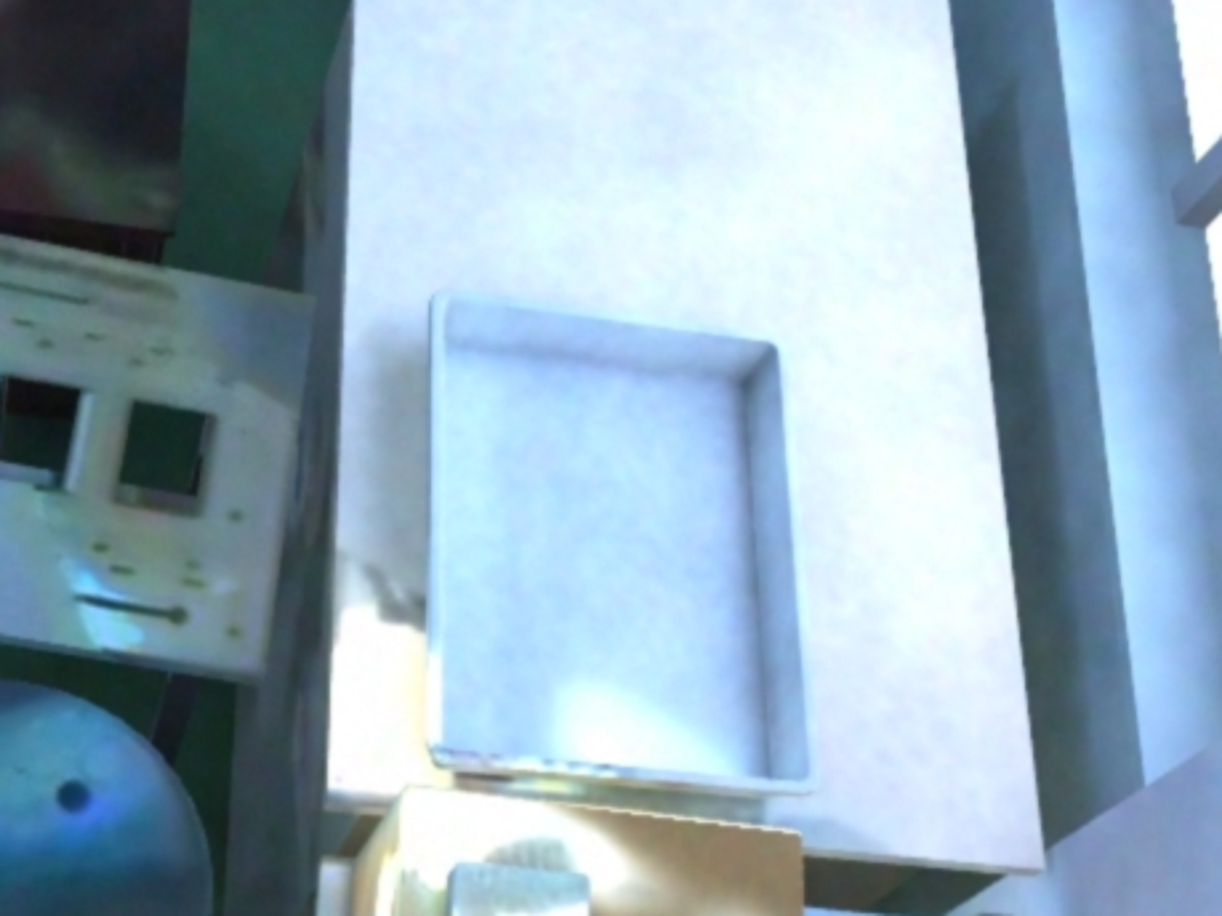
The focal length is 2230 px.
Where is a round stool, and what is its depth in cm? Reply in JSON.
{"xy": [57, 858], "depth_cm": 170.8}
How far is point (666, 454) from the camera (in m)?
1.803
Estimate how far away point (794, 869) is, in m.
1.510
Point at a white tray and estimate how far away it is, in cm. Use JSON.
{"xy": [576, 523], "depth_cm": 175.4}
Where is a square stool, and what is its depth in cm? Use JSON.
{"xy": [166, 573], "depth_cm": 181.4}
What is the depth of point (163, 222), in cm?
214.4
